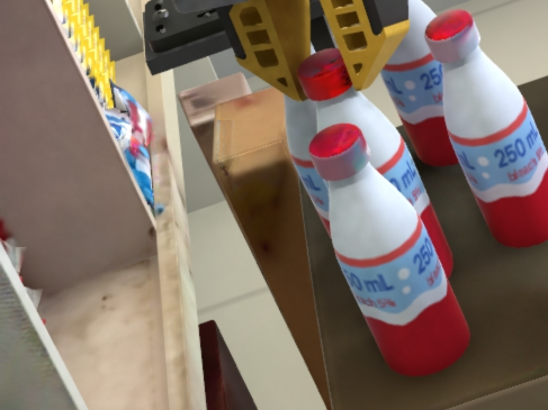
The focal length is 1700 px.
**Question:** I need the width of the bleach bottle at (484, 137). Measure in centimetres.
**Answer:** I'd say 4.4 centimeters.

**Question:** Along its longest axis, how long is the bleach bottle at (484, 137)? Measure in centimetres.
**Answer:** Roughly 13.3 centimeters at its longest.

